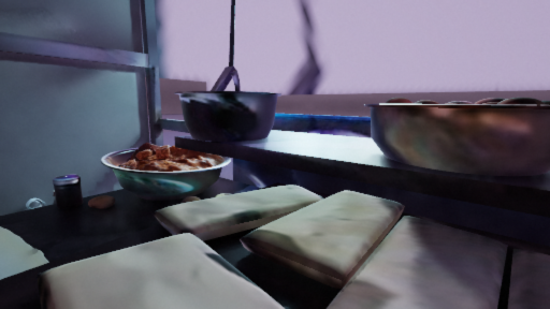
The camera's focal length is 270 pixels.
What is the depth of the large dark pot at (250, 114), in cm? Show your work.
True size ≈ 19.1 cm
Opposite edges: (183, 116), (274, 116)
Size in pixels = 274 - 183 = 91 px
Depth = focal length × true size / size in pixels = 270 × 19.1 / 91 = 56.7 cm
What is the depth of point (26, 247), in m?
0.500
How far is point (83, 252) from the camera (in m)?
0.222
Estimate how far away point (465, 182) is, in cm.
28.6
